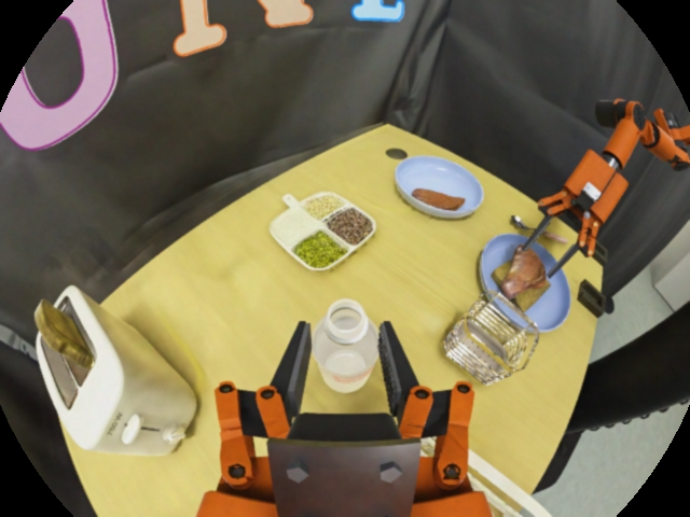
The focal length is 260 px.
Between the spot at (412, 325) and the white divided dish @ (322, 224), which is at greater depth?
white divided dish @ (322, 224)
Between the blue plate @ (450, 179) and the white toaster @ (147, 401), which is at greater depth?
blue plate
Between the spot at (343, 152) and the metal wire basket @ (469, 344), which is at greater depth?
spot at (343, 152)
Between the bottle @ (348, 325) and the spot at (284, 338), which is at greater depth?
spot at (284, 338)
Between the spot at (507, 443) and the brown steak @ (525, 279), which is at greater depth?
brown steak @ (525, 279)
